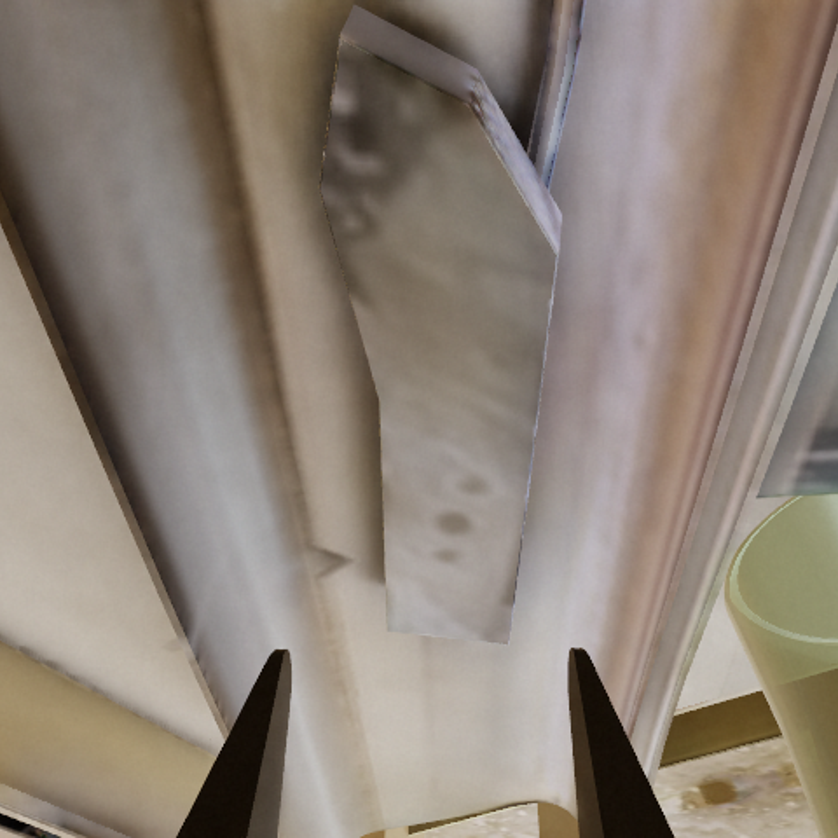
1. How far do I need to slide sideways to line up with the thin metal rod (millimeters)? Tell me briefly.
14 millimeters right.
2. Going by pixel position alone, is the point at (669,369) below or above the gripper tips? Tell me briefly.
The point at (669,369) appears above the gripper tips in the 2D image.
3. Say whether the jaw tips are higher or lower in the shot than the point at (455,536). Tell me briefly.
In the shot, the jaw tips appear lower than the point at (455,536).
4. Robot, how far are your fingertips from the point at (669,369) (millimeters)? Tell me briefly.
Approximately 54 millimeters.
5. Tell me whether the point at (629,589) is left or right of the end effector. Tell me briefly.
Confirmed: right.
